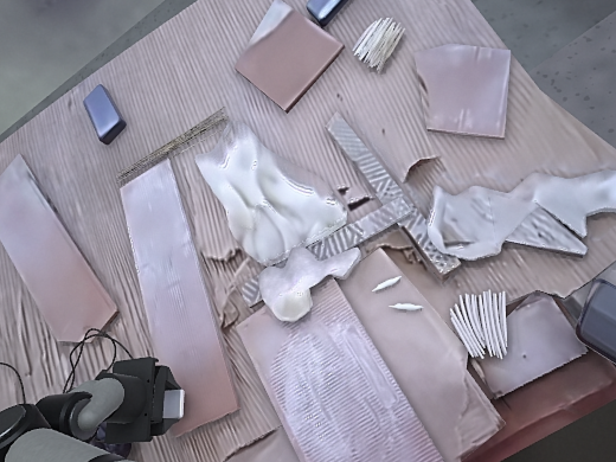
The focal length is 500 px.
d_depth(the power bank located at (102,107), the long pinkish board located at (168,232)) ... 14cm
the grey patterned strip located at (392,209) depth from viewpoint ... 73cm
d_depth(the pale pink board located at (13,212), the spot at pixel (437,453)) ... 40cm
